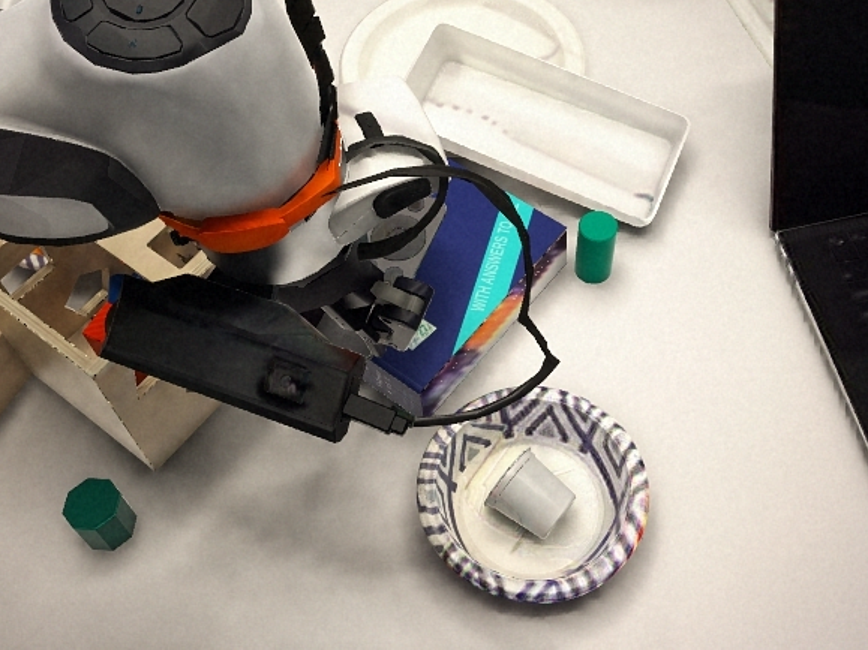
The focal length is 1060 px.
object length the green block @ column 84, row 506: 5 cm
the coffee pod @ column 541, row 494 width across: 5 cm
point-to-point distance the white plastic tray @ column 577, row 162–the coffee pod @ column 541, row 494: 31 cm
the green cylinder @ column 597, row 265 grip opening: 3 cm
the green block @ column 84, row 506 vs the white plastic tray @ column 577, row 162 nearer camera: the green block
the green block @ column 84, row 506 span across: 4 cm
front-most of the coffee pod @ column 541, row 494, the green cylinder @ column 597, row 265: the coffee pod
